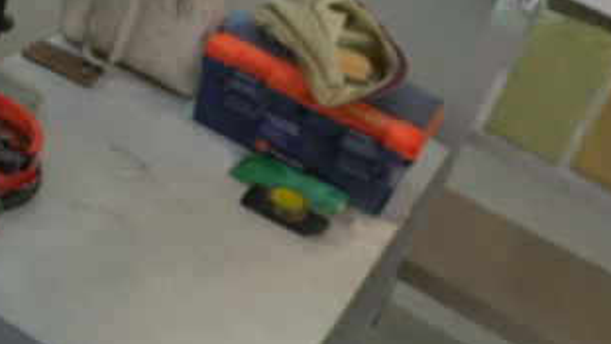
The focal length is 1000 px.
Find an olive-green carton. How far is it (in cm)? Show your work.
Position in the image: (562, 52)
Endpoints: (517, 58), (595, 97)
Span in pixels = √((595 - 517)² + (97 - 58)²) = 87 px
Physical span ≈ 15.6 cm
Depth = focal length × physical span / span in pixels = 1000 × 15.6 / 87 = 179.3 cm
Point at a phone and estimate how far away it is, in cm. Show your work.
Position in the image: (83, 75)
Endpoints: (27, 45), (99, 81)
Span in pixels = √((99 - 27)² + (81 - 45)²) = 80 px
Physical span ≈ 15.5 cm
Depth = focal length × physical span / span in pixels = 1000 × 15.5 / 80 = 193.8 cm
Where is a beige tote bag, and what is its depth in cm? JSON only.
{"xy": [136, 30], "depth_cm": 182.6}
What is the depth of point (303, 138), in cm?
169.7
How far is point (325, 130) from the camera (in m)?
1.662
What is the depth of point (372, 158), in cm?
162.7
